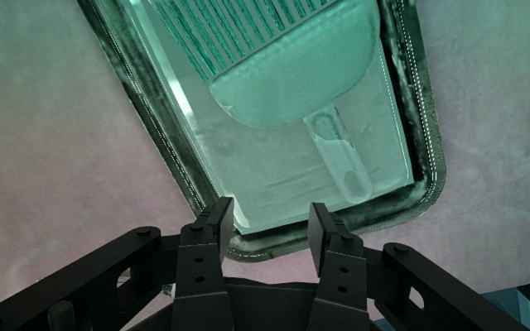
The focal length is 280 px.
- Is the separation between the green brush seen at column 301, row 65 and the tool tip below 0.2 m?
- yes
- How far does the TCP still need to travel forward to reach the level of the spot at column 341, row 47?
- 5.6 cm
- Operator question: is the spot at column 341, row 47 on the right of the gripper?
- yes
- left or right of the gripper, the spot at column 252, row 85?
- left
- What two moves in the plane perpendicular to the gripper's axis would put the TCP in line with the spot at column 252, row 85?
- left by 1.4 cm, then up by 7.1 cm
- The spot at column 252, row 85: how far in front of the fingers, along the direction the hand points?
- 5.8 cm
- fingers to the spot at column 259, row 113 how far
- 8.0 cm
